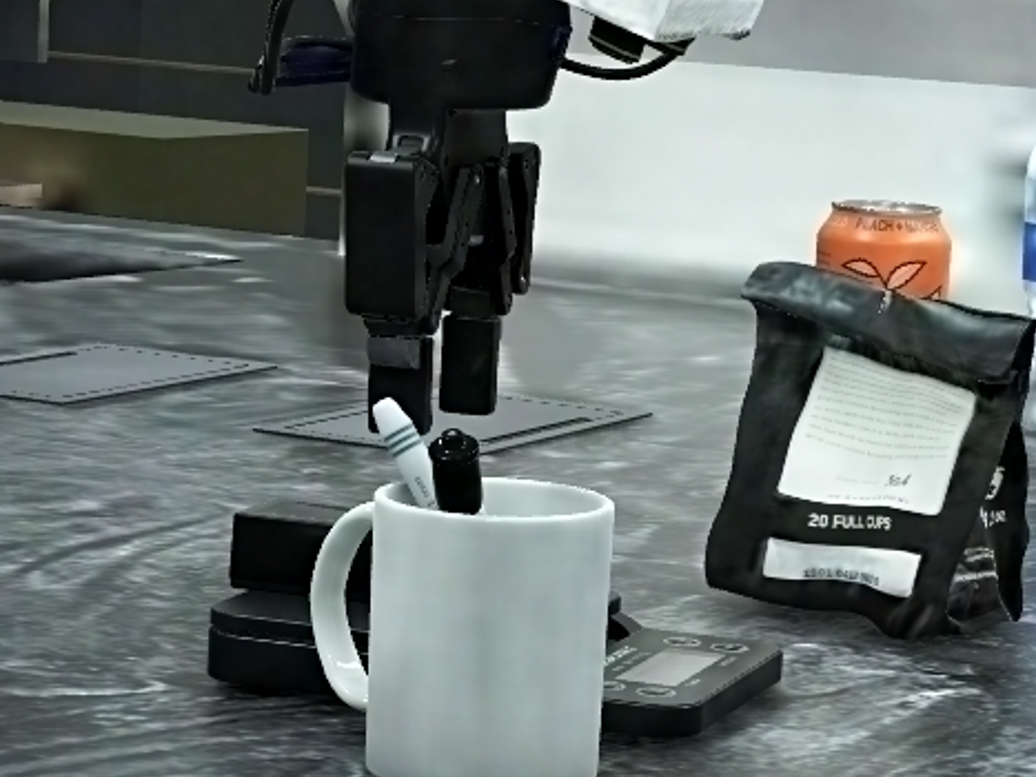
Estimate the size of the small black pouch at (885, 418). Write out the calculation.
Real span ≈ 14.1 cm
Endpoints: (858, 616), (903, 295)
Span in pixels = √((903 − 858)² + (616 − 295)²) = 324 px
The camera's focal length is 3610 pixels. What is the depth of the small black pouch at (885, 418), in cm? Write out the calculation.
Distance = focal length × real span / span in pixels = 3610 × 14.1 / 324 = 157.1 cm
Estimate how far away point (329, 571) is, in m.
1.278
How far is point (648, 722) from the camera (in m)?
1.293
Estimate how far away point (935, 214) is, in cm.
175.4
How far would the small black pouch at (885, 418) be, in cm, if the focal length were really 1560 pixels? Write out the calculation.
Distance = focal length × real span / span in pixels = 1560 × 14.1 / 324 = 67.9 cm
